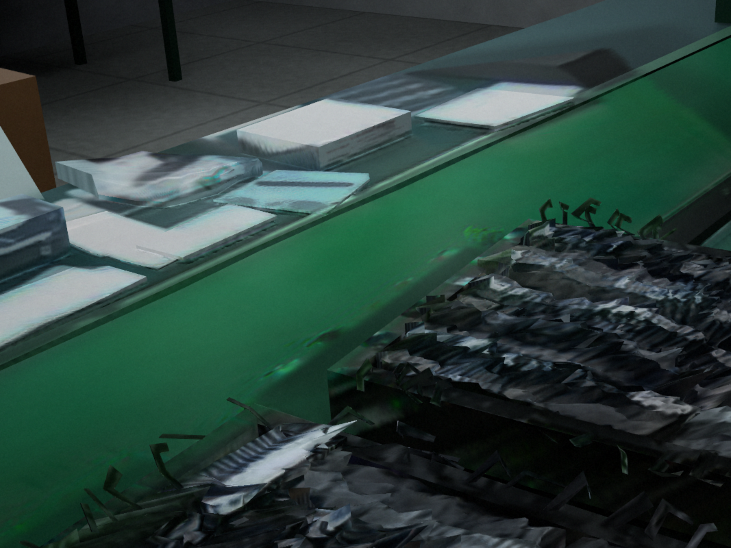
- Determine the distance from the surface at (60, 455) to the large dark grey tray near (513, 503). I need it in centimeters. Digits only.
= 32.1
- Determine the distance from the surface at (163, 313) to the surface at (103, 367). I need it in centimeters. Digits only.
= 9.3
- Determine the distance from the surface at (503, 316) to the surface at (508, 63). I need it in centimeters. Digits only.
= 97.8
- Determine the distance from the surface at (119, 209) to the surface at (305, 346). I need it in centimeters. Digits only.
= 40.0
- Compute the depth of the large dark grey tray near (513, 503) in camera coordinates. I need it in centimeters. Digits only.
= 56.0
- depth of the surface at (503, 316)
I need it in centimeters. Digits only.
= 74.1
- How far is the surface at (119, 209) beyond the surface at (305, 346) as seen from the camera? I need it in centimeters. Digits only.
= 31.7
